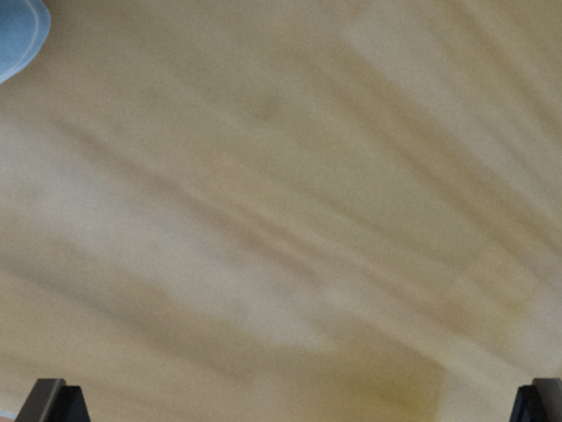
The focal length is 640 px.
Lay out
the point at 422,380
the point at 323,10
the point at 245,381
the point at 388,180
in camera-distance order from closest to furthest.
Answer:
the point at 323,10
the point at 388,180
the point at 245,381
the point at 422,380

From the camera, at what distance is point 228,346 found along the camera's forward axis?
29.9 cm

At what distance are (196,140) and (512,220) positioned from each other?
16.8cm

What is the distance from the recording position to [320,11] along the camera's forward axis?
0.773ft

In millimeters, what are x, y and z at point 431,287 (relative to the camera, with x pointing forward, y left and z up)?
(322, -76, -39)

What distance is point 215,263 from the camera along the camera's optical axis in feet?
0.900

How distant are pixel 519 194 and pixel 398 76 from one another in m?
0.098

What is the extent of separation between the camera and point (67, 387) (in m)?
0.109

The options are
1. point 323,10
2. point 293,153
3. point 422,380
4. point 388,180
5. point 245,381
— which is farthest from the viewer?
point 422,380

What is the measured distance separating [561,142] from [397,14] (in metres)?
0.115

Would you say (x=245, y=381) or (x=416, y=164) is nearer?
(x=416, y=164)

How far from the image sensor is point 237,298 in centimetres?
28.7

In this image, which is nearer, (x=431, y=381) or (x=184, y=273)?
(x=184, y=273)

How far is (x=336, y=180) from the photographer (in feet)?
0.896

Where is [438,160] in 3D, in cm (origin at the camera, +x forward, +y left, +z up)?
(28.5, -7.1, 2.3)

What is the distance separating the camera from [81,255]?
0.253m

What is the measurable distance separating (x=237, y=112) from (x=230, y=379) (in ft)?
0.444

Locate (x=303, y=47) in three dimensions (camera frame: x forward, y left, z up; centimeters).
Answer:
(24.0, -0.8, 6.1)

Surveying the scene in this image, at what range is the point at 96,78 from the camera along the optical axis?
22.3 cm

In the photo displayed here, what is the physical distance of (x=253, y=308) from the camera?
11.51 inches

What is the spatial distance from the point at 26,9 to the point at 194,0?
0.246 feet

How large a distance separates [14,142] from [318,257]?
0.135 meters

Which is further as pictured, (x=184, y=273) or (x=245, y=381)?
(x=245, y=381)
